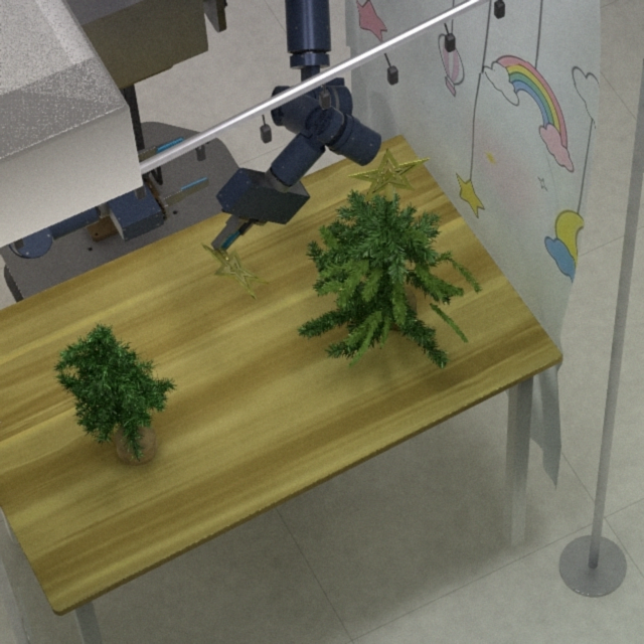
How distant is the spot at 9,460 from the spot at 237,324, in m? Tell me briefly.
About 0.50 m.

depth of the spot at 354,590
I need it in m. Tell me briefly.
Roughly 5.06 m from the viewpoint.

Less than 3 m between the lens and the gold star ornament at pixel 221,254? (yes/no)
no

